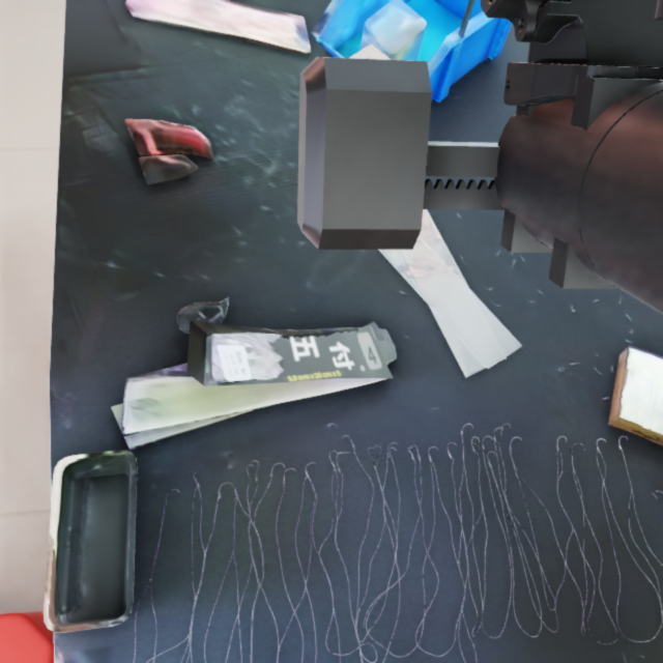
proximity winner the long pink packet near x=251, y=22 vs the small red wedge near x=185, y=140: The small red wedge
estimated 3D distance, the flat pinched strip near x=462, y=309 to the small red wedge near x=185, y=140: 29 cm
depth to the black tray near x=93, y=546: 50 cm
the flat pinched strip near x=462, y=309 distance to camera: 63 cm
